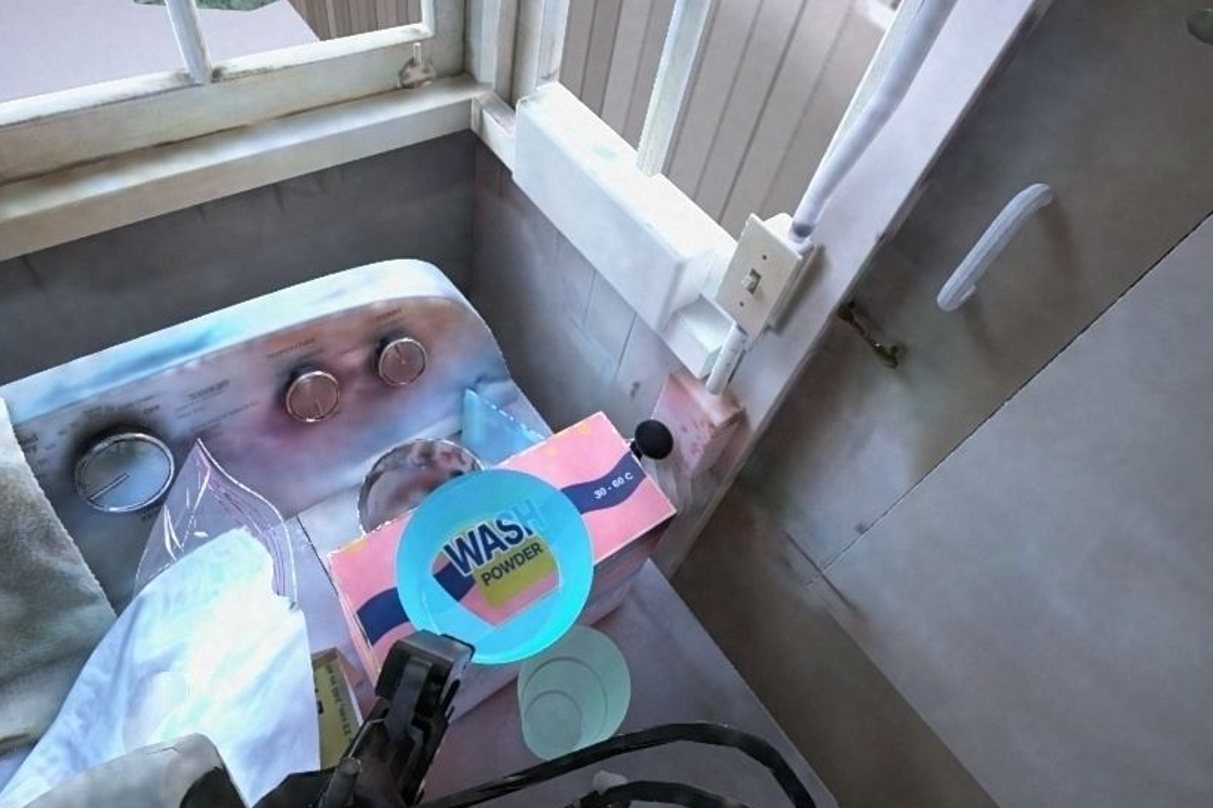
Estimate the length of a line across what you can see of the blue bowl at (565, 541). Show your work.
True span ≈ 12.0 cm
Edge pixels: (412, 516), (579, 610)
Span in the image = √((579 - 412)² + (610 - 516)²) = 192 px
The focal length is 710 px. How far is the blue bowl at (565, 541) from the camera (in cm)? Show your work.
Distance from the camera = focal length × true span / span in the image = 710 × 12.0 / 192 = 44.4 cm
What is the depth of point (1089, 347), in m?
0.449
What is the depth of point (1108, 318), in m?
0.433
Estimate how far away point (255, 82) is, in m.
0.743
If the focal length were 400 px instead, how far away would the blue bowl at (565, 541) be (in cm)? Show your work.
Distance from the camera = focal length × true span / span in the image = 400 × 12.0 / 192 = 25.0 cm
